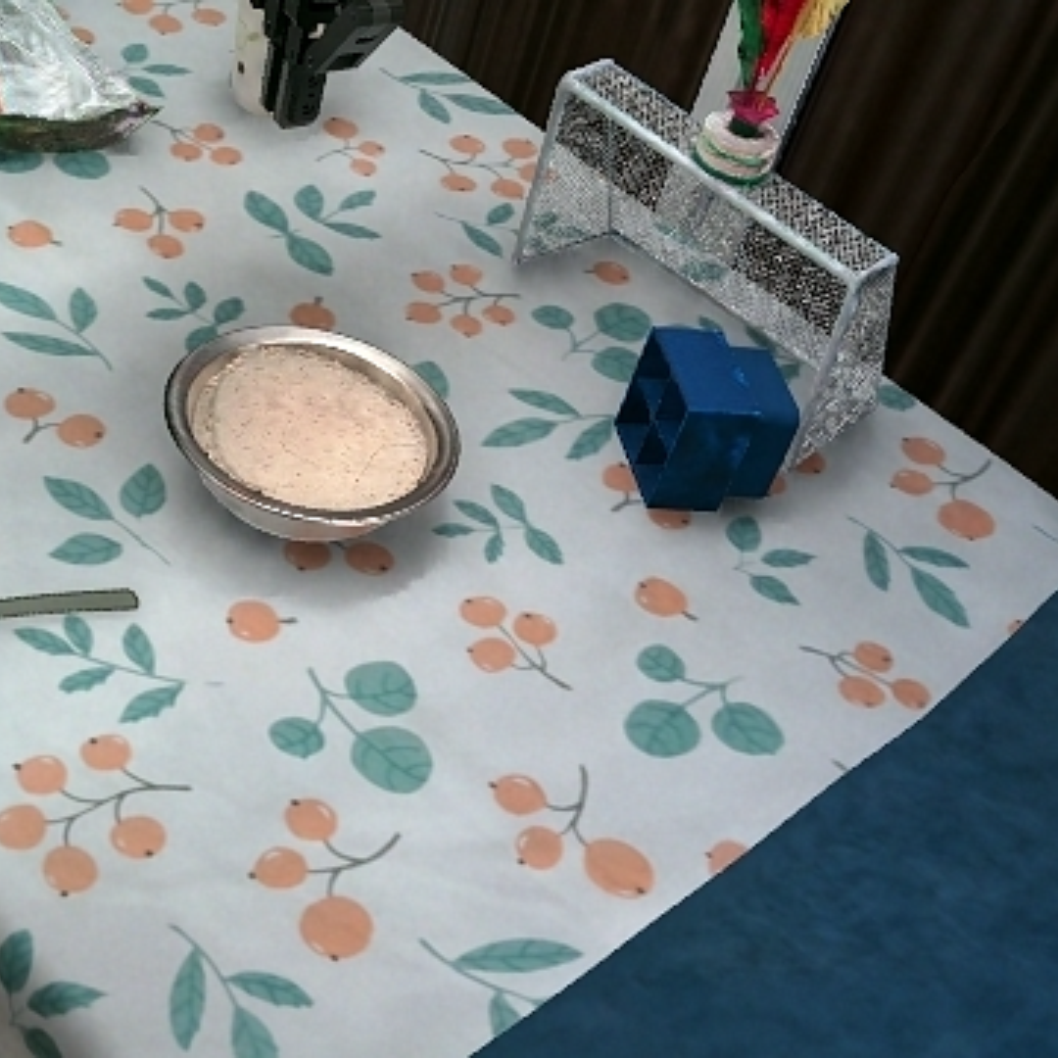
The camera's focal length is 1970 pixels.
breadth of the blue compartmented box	85 millimeters
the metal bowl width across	134 millimeters
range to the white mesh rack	907 millimeters
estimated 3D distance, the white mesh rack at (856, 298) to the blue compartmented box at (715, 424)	86 millimeters
